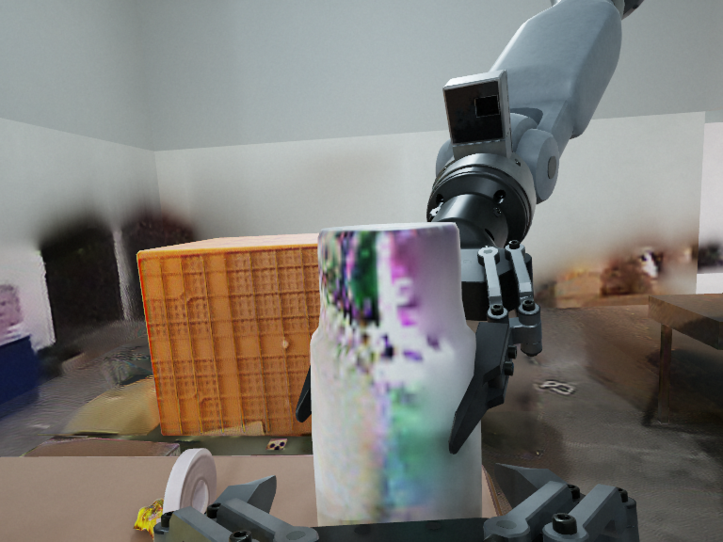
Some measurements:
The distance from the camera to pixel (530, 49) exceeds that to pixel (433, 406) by 28 cm.
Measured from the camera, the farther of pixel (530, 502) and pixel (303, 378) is pixel (303, 378).
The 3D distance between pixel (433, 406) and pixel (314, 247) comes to 79 cm.
